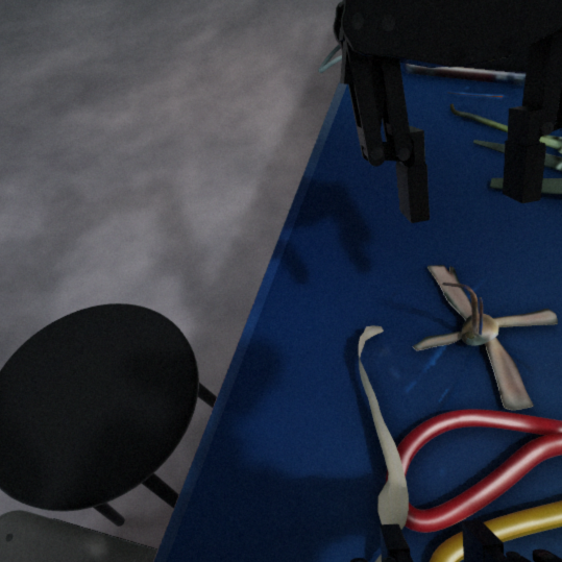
### Find which of point (548, 279) and the pale corn husk strip at (396, 513) is closer to the robot's fingertips.
Options: the pale corn husk strip at (396, 513) | point (548, 279)
the pale corn husk strip at (396, 513)

### Which direction along each gripper axis, and how far, to get the fingertips on point (298, 379)?
Options: 5.3 cm to the right, 5.1 cm up, 13.0 cm forward | 5.3 cm to the left, 5.1 cm down, 13.0 cm forward | 5.3 cm to the right, 5.1 cm down, 13.0 cm forward | 5.3 cm to the left, 5.1 cm up, 13.0 cm forward
5.3 cm to the left, 5.1 cm up, 13.0 cm forward

